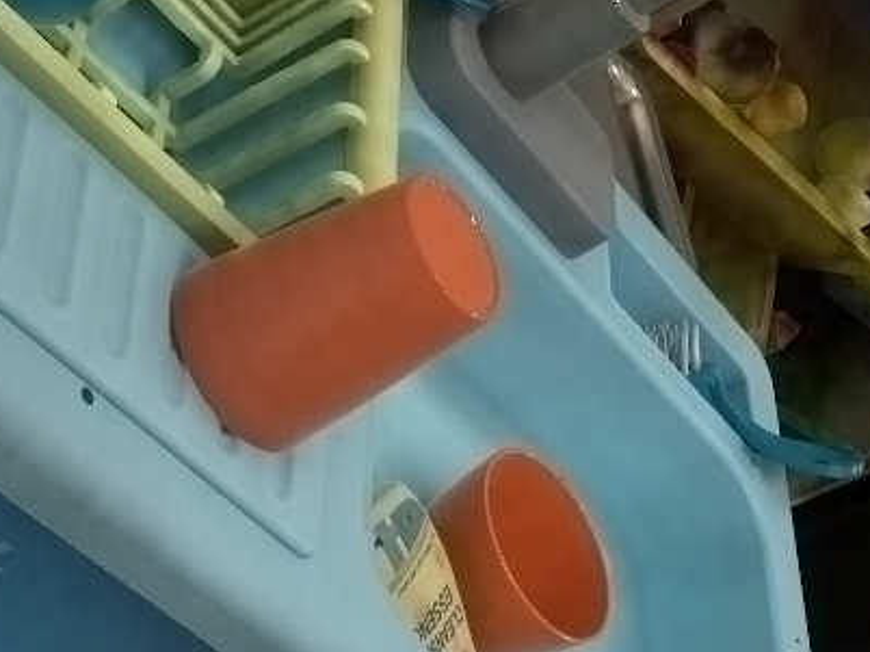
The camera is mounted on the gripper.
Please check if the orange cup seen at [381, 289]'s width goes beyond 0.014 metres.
Yes

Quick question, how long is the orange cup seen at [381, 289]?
0.063 metres

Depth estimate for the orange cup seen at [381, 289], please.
0.348 metres

